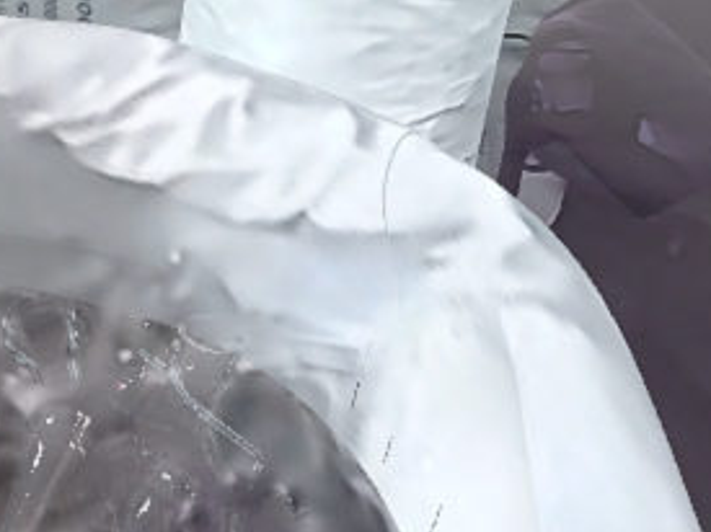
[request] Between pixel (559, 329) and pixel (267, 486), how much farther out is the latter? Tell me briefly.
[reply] Behind pixel (559, 329), at a greater camera distance, sits pixel (267, 486), by 105 mm.
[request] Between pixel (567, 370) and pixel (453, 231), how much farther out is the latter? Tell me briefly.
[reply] Behind pixel (567, 370), at a greater camera distance, sits pixel (453, 231), by 52 mm.
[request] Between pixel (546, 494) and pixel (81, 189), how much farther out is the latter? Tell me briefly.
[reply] Behind pixel (546, 494), at a greater camera distance, sits pixel (81, 189), by 145 mm.
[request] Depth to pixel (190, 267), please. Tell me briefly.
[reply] Pixel (190, 267) is at a depth of 393 mm.
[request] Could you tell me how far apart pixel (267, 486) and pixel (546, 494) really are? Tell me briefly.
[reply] Measured point to point, pixel (267, 486) and pixel (546, 494) are 155 mm apart.
